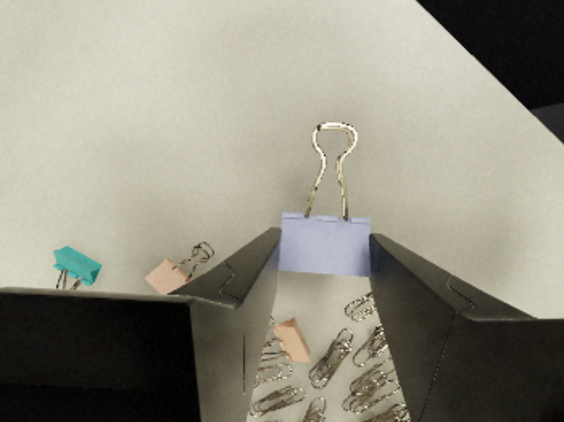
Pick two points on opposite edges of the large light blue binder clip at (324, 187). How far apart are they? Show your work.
Physical size ≈ 5.2 cm
Edges: (324, 122), (324, 273)
Apparent size = 273 − 122 = 151 px
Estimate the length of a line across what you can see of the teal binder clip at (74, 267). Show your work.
Physical size ≈ 2.4 cm
Edges: (53, 267), (101, 267)
Apparent size = 101 − 53 = 48 px
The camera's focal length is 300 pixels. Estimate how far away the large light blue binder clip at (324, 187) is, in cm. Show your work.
Distance = focal length × physical size ÷ apparent size = 300 × 5.2 ÷ 151 = 10.3 cm
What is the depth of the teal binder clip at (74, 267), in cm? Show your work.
Distance = focal length × physical size ÷ apparent size = 300 × 2.4 ÷ 48 = 15.0 cm
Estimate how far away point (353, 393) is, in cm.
15.2
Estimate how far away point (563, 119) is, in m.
0.457
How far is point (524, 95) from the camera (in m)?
0.803
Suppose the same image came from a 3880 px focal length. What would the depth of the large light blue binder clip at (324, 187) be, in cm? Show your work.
Distance = focal length × physical size ÷ apparent size = 3880 × 5.2 ÷ 151 = 133.6 cm
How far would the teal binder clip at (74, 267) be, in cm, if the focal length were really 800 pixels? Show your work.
Distance = focal length × physical size ÷ apparent size = 800 × 2.4 ÷ 48 = 40.0 cm
